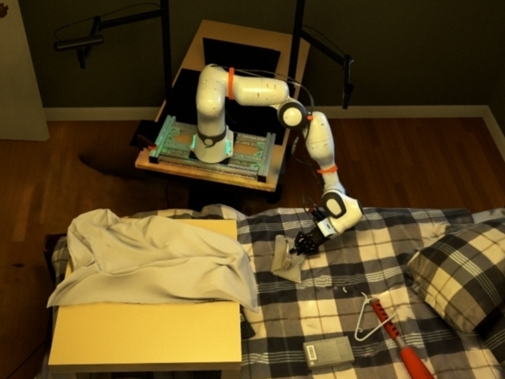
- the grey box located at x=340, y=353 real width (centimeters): 10
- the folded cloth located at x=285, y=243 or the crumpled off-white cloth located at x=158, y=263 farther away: folded cloth
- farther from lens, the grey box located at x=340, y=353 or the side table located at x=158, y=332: grey box
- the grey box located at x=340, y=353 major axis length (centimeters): 18
